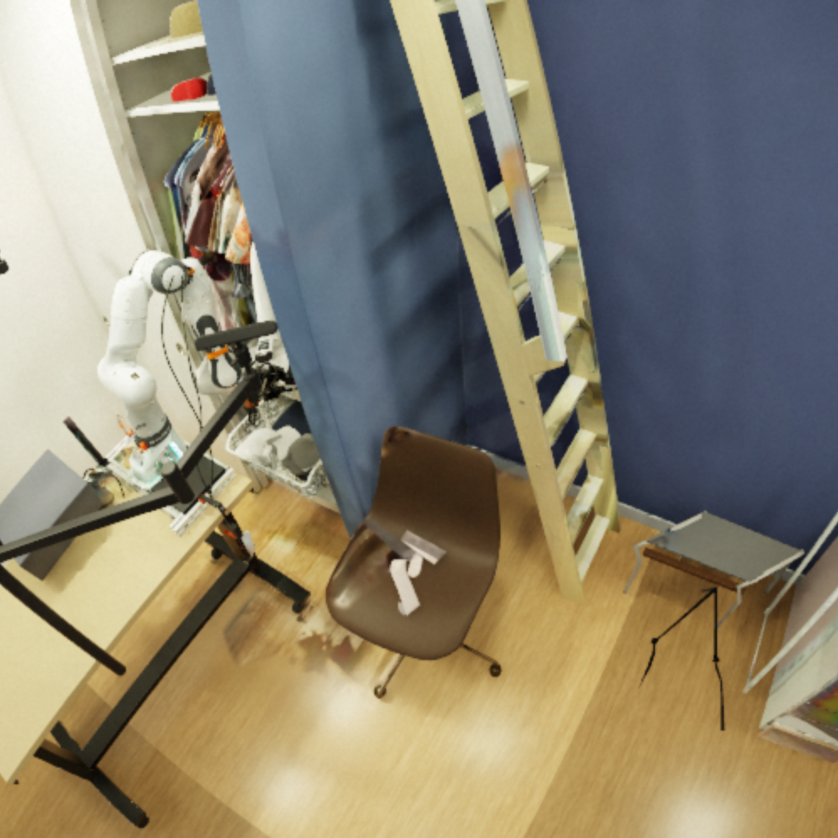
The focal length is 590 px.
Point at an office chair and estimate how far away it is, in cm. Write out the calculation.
Pixel: (412, 491)
Opposite edges: (411, 430), (414, 658)
Span in pixels = sqrt((414 - 411)^2 + (658 - 430)^2) = 228 px
Real span: about 72.7 cm
Distance = focal length * real span / span in pixels = 590 * 72.7 / 228 = 188.1 cm
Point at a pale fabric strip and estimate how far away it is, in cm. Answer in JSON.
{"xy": [430, 549], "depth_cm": 202.1}
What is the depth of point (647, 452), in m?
2.30
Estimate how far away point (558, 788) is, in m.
1.93
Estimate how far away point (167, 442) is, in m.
1.63
